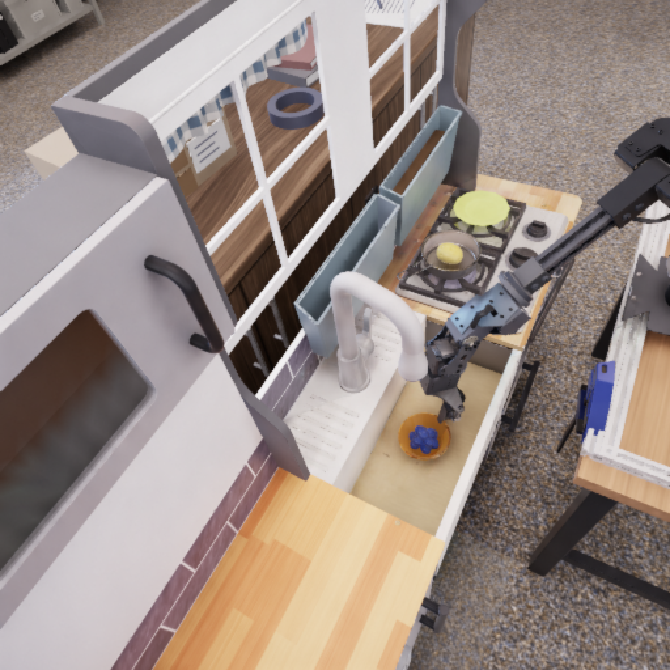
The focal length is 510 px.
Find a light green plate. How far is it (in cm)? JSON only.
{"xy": [491, 203], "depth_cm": 93.0}
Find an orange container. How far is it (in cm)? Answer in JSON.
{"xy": [405, 445], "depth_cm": 79.2}
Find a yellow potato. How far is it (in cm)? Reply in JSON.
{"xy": [446, 253], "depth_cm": 83.2}
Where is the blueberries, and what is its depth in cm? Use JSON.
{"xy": [422, 439], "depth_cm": 77.6}
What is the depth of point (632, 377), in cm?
70.9
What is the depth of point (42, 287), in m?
0.258
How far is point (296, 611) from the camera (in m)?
0.599
